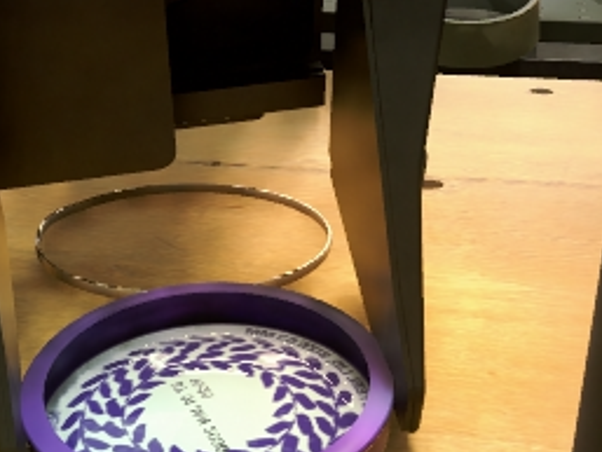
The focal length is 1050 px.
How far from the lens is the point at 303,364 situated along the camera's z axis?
20.4cm

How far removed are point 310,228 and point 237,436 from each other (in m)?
0.116

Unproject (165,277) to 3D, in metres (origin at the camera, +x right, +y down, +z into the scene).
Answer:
(-0.034, 0.013, 0.259)

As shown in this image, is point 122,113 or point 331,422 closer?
point 331,422

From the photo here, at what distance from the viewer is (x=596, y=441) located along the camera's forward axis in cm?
10.8

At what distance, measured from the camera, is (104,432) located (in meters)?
0.185

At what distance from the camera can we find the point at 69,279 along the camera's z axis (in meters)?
0.253

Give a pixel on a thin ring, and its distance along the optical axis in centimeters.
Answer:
[99, 291], 24.8 centimeters

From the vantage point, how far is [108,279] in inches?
10.13

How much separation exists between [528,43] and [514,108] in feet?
0.558

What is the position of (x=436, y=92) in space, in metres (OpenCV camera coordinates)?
(0.055, -0.055, 0.436)

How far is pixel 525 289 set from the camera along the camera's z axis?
0.257 meters

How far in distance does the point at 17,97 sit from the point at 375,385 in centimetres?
9.5

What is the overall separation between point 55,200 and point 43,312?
3.04 inches

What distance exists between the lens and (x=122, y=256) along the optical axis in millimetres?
271

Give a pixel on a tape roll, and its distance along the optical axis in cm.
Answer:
(523, 26), 56.1 cm

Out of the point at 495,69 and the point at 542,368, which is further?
the point at 495,69

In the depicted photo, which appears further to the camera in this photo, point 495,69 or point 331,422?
point 495,69

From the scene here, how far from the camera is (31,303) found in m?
0.244
